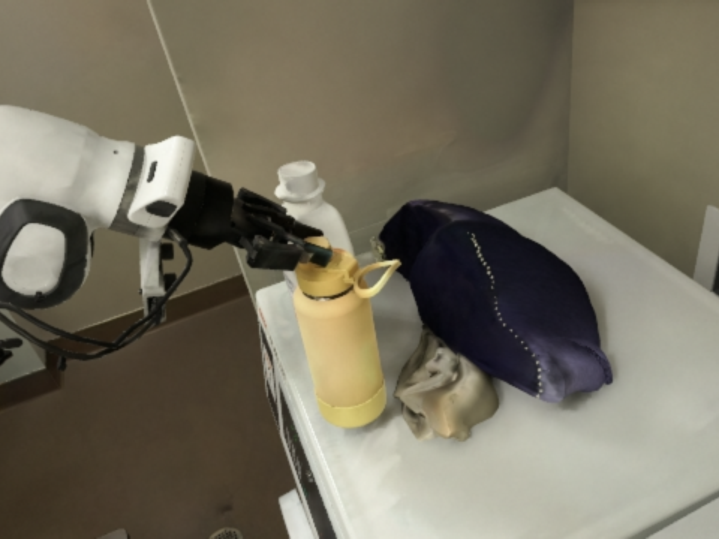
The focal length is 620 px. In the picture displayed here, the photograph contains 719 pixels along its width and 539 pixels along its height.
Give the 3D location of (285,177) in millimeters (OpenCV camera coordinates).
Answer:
(-101, -126, 853)

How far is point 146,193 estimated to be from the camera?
0.570 m

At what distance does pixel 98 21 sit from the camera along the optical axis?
2257mm

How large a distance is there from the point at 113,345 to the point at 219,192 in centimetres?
19.5

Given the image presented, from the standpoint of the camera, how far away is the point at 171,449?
93.28 inches

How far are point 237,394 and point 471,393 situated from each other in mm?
1883

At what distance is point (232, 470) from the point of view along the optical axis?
224.0 centimetres

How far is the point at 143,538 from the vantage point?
6.842ft

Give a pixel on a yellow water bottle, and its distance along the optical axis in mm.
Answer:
(358, 381), 773 mm

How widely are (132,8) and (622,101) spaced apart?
1823 millimetres

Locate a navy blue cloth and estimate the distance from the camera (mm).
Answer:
[489,286], 855 mm

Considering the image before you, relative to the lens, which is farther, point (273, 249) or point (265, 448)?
point (265, 448)

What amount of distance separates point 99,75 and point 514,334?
2.090 m

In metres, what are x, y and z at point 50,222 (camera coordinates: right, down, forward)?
(-0.270, -0.041, 0.555)

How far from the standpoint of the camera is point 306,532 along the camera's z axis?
3.623ft

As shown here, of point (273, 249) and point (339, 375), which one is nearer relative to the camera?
point (273, 249)

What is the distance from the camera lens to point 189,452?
7.684ft

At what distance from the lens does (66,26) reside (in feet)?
7.319

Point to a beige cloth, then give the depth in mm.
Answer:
(427, 407), 813 mm

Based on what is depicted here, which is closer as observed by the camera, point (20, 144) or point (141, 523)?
point (20, 144)
